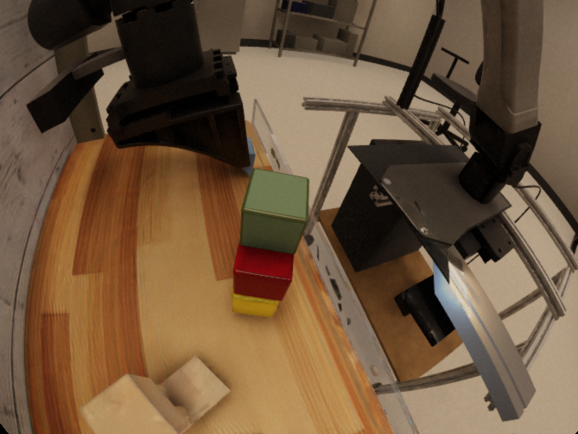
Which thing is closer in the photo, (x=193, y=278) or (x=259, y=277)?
(x=259, y=277)

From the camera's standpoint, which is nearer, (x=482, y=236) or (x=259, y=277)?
(x=259, y=277)

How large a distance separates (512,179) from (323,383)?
0.963 ft

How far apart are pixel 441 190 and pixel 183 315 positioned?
28.9 centimetres

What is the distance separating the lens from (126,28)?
0.100 meters

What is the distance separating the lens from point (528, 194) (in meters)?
0.366

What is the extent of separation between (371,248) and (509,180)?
14.24 inches

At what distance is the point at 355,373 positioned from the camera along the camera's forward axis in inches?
5.71

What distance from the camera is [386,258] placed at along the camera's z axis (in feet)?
2.074

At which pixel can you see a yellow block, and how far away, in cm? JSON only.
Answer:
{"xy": [240, 304], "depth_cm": 14.6}

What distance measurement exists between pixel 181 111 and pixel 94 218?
12.7 centimetres

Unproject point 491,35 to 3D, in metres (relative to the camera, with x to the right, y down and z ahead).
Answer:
(0.179, -0.157, 0.128)

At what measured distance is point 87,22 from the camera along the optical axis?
0.296 feet

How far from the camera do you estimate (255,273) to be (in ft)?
0.390

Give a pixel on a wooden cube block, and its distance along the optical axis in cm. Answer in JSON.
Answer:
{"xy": [123, 430], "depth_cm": 5.3}

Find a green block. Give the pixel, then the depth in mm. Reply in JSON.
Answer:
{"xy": [267, 193], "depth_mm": 113}

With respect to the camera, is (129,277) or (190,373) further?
(129,277)

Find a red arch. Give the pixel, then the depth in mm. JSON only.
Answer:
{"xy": [255, 277], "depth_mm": 120}

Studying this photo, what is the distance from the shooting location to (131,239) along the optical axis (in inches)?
6.97

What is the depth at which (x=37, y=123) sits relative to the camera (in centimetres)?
10.0

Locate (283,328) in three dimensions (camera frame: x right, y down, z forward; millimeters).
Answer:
(-4, 76, 160)
